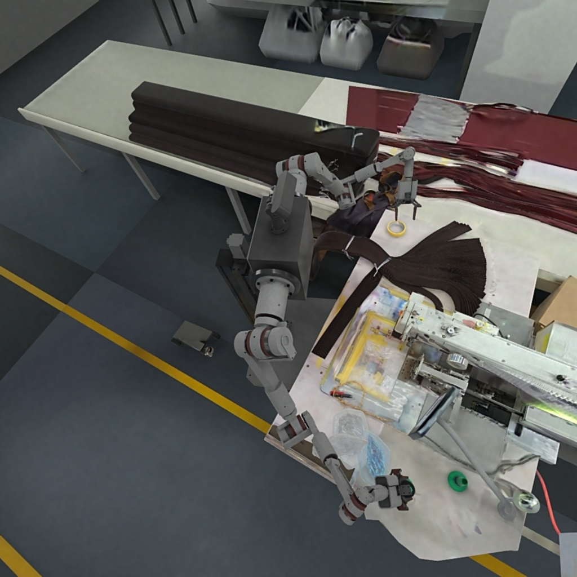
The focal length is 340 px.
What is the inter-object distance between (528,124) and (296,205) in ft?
6.356

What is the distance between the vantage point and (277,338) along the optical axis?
3.240 feet

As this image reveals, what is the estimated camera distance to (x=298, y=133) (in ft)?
6.719

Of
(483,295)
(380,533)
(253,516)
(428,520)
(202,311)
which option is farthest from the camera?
(202,311)

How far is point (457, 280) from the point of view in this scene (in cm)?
163.2

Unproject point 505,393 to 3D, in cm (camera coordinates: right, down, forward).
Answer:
(87.1, 41.9, 138.1)

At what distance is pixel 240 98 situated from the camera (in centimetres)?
275.4

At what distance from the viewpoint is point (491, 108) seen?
7.514 feet

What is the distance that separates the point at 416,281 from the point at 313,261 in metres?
0.691

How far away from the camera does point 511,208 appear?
188.8cm

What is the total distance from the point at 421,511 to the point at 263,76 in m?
3.098

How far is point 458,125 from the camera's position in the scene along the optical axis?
2.253 m

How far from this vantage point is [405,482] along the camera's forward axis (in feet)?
3.744

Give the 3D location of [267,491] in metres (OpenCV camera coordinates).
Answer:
(-0.127, 1.217, 2.062)

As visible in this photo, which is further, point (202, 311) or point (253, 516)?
point (202, 311)

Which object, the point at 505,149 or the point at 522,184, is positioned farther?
the point at 505,149

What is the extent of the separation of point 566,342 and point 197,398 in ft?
6.836
